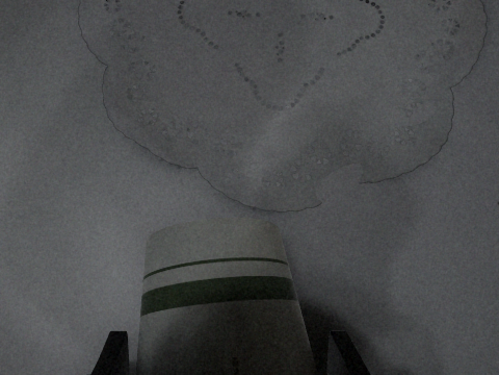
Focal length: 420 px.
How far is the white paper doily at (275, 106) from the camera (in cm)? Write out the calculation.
Physical size ≈ 20.7 cm
Edge pixels: (104, 106), (454, 106)
Size in the image = 454 - 104 = 350 px
Depth = focal length * physical size / size in the image = 420 * 20.7 / 350 = 24.8 cm
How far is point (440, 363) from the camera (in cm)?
21.2
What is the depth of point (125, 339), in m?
0.174
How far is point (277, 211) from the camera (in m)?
0.230
